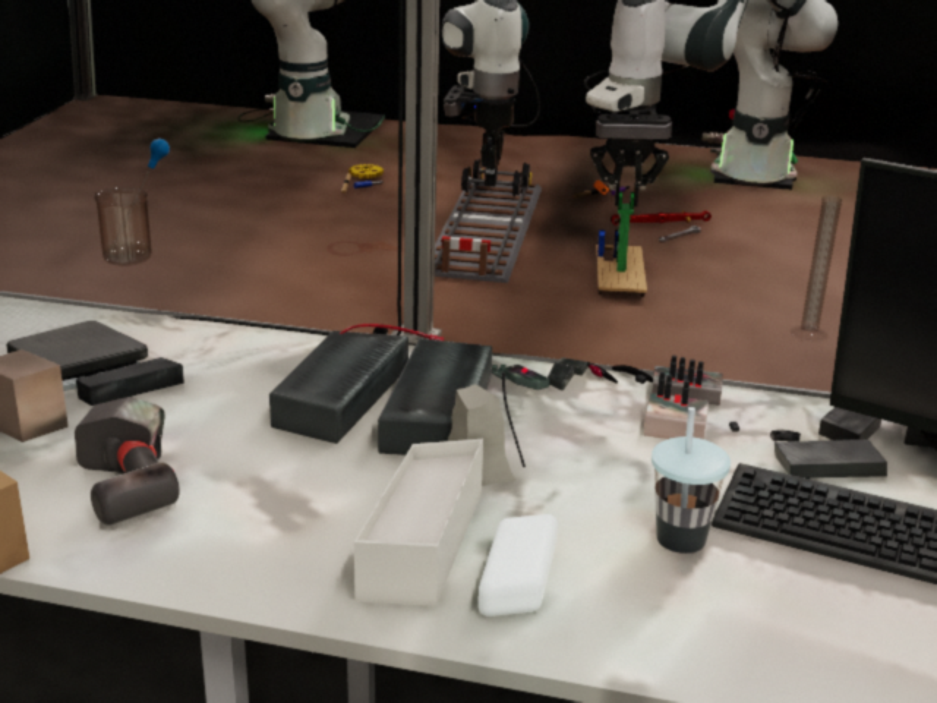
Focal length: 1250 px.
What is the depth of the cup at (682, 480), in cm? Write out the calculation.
Physical size ≈ 8.0 cm
Opposite edges: (654, 480), (722, 480)
Size in the image = 722 − 654 = 68 px
Depth = focal length × physical size / size in the image = 1250 × 8.0 / 68 = 147.1 cm
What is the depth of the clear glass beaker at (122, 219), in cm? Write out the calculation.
Physical size ≈ 14.9 cm
Opposite edges: (120, 187), (126, 266)
Size in the image = √((126 − 120)² + (266 − 187)²) = 79 px
Depth = focal length × physical size / size in the image = 1250 × 14.9 / 79 = 235.8 cm
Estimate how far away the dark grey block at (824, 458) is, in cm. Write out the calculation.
Physical size ≈ 14.4 cm
Opposite edges: (775, 458), (883, 458)
Size in the image = 883 − 775 = 108 px
Depth = focal length × physical size / size in the image = 1250 × 14.4 / 108 = 166.7 cm
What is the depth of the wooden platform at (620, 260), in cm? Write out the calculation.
Physical size ≈ 15.5 cm
Opposite edges: (619, 205), (622, 291)
Size in the image = √((622 − 619)² + (291 − 205)²) = 86 px
Depth = focal length × physical size / size in the image = 1250 × 15.5 / 86 = 225.3 cm
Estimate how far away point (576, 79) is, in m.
2.984
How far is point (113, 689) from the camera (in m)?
2.316
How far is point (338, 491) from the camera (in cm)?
163.9
